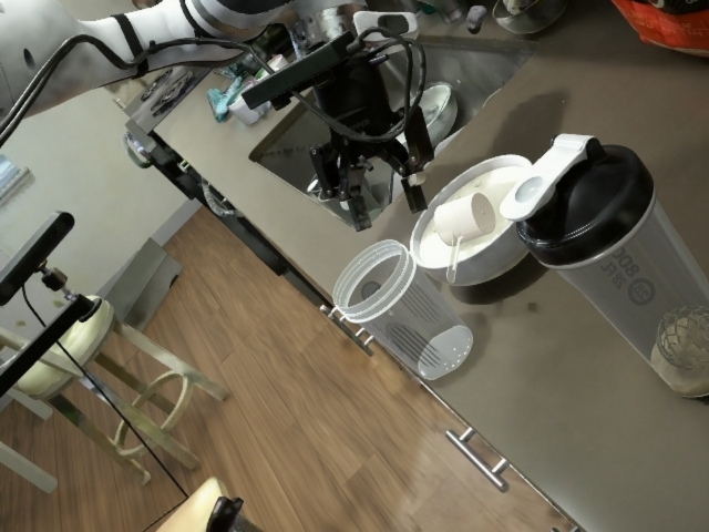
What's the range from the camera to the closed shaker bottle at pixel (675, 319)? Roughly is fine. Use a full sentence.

The camera depth at the closed shaker bottle at pixel (675, 319) is 59 centimeters.

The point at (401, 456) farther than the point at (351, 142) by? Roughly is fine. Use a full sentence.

The depth of the point at (401, 456) minus the depth of the point at (351, 142) comes out to 145 centimeters.

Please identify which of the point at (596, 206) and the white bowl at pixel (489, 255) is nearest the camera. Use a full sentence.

Looking at the point at (596, 206) and the white bowl at pixel (489, 255), the camera sits closer to the point at (596, 206).

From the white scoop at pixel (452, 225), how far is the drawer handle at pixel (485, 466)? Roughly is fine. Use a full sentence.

The actual distance between the white scoop at pixel (452, 225) and the drawer handle at pixel (485, 466) is close to 27 centimeters.

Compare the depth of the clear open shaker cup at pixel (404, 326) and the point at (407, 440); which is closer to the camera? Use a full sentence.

Comparing the clear open shaker cup at pixel (404, 326) with the point at (407, 440), the nearer to the camera is the clear open shaker cup at pixel (404, 326).

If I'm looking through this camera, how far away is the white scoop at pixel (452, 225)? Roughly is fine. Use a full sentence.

In camera coordinates, the white scoop at pixel (452, 225) has a depth of 87 centimeters.

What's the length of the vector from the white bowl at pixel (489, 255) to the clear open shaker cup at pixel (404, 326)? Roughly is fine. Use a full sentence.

The segment joining the white bowl at pixel (489, 255) and the clear open shaker cup at pixel (404, 326) has a length of 12 centimeters.

